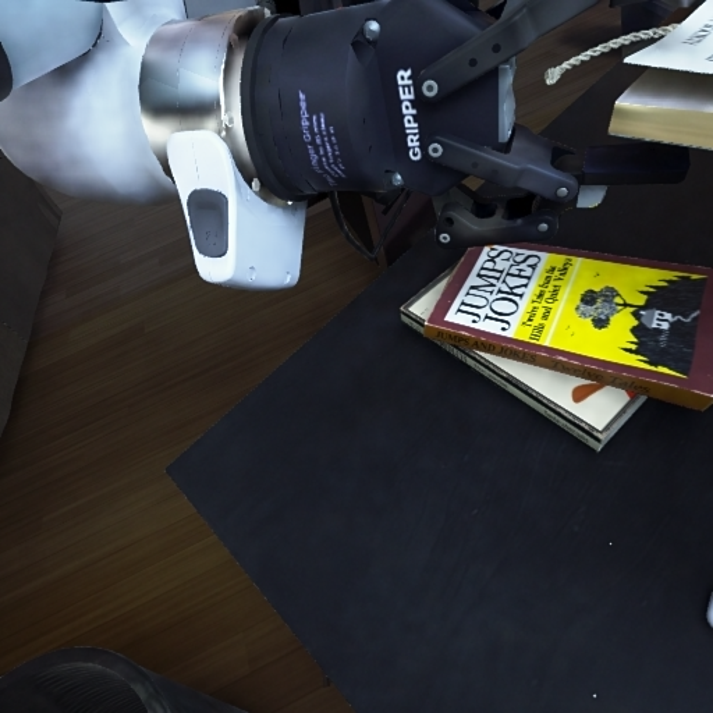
From the viewpoint of this photo, the spot at x=469, y=667 is 23 centimetres away.
The straight-line distance between the spot at x=22, y=120 and the beige rope at x=553, y=75 is 64 centimetres.
Along the optical axis, the spot at x=465, y=261 is offset behind the spot at x=215, y=170 by 17 centimetres.
Looking at the spot at x=503, y=389 and the beige rope at x=553, y=75, what sits nearer the lens is the spot at x=503, y=389.
Between the spot at x=151, y=121 and the spot at x=383, y=414, the object deeper in the scene is the spot at x=383, y=414.
The camera sees the spot at x=22, y=120 at a depth of 24 centimetres.
